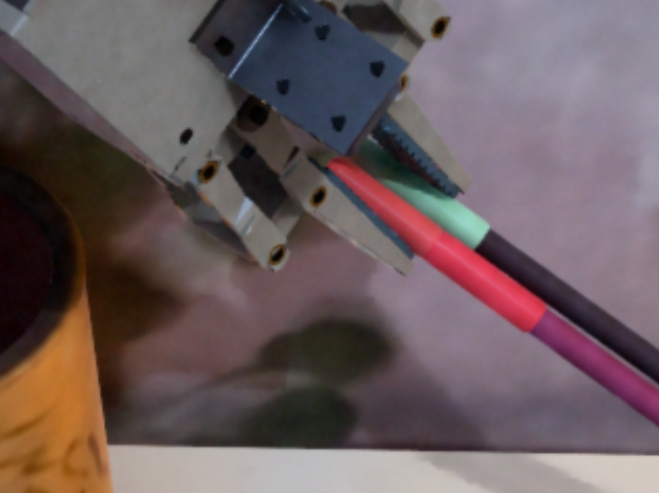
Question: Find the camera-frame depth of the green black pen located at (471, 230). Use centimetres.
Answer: Estimated at 83.7 cm.

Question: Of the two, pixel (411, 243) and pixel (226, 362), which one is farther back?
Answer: The more distant is pixel (226, 362).

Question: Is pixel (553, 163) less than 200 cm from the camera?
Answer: Yes.

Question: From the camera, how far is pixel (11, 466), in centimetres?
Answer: The depth is 85.8 cm.

